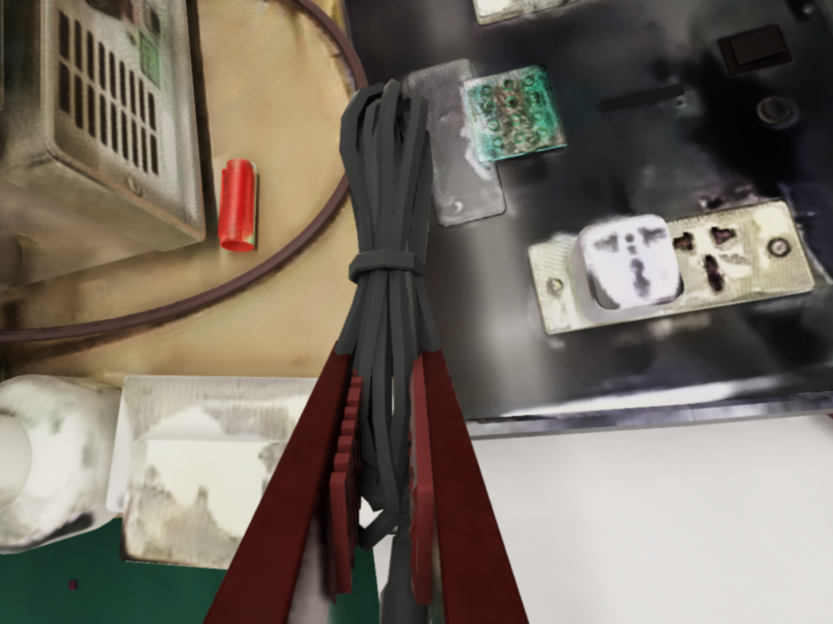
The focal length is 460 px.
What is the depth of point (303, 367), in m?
0.24
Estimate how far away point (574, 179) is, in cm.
24.9
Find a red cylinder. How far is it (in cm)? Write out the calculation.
Location: (238, 224)
Opposite edges: (235, 251), (238, 158)
Apparent span = √((238 - 235)² + (251 - 158)²) = 93 px
Real span ≈ 5.1 cm
Depth = focal length · real span / apparent span = 460 · 5.1 / 93 = 25.2 cm
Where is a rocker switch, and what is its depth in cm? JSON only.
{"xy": [771, 42], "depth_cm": 24.1}
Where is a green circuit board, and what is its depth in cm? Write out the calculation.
Location: (518, 127)
Opposite edges: (466, 128), (556, 106)
Apparent span = √((556 - 466)² + (128 - 106)²) = 93 px
Real span ≈ 5.1 cm
Depth = focal length · real span / apparent span = 460 · 5.1 / 93 = 25.2 cm
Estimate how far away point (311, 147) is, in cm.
26.4
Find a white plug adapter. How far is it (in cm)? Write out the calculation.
Location: (614, 267)
Opposite edges: (616, 220), (635, 317)
Apparent span = √((635 - 616)² + (317 - 220)²) = 99 px
Real span ≈ 4.6 cm
Depth = focal length · real span / apparent span = 460 · 4.6 / 99 = 21.4 cm
